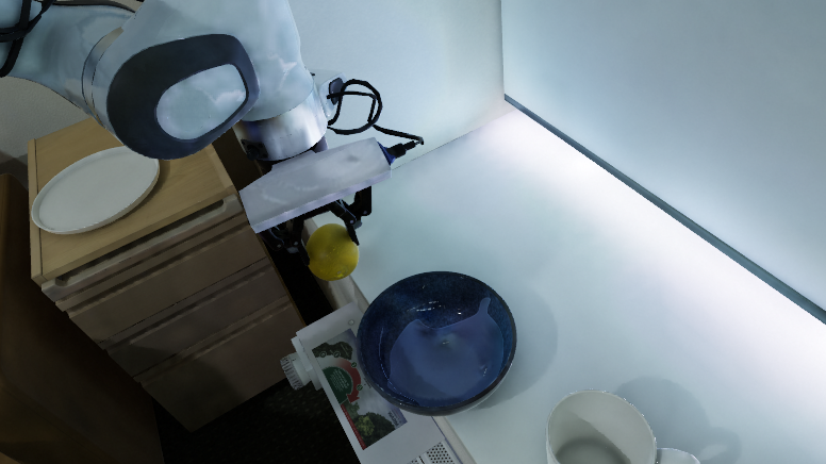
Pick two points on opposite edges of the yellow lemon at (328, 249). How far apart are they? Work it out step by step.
True span ≈ 6.7 cm
Edges: (316, 230), (345, 276)
Span in pixels = √((345 - 316)² + (276 - 230)²) = 54 px
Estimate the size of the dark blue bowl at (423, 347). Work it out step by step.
True span ≈ 18.5 cm
Edges: (367, 308), (505, 377)
Span in pixels = √((505 - 367)² + (377 - 308)²) = 154 px
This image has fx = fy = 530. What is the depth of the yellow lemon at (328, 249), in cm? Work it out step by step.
Distance = focal length × true span / span in pixels = 530 × 6.7 / 54 = 65.8 cm
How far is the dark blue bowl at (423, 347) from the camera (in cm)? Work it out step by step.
Distance = focal length × true span / span in pixels = 530 × 18.5 / 154 = 63.7 cm
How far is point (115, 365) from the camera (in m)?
1.368
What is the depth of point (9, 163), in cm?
150.6
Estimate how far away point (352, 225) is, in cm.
61.2
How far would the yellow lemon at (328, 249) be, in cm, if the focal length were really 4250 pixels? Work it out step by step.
Distance = focal length × true span / span in pixels = 4250 × 6.7 / 54 = 527.3 cm
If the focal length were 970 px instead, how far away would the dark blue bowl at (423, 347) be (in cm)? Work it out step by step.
Distance = focal length × true span / span in pixels = 970 × 18.5 / 154 = 116.5 cm
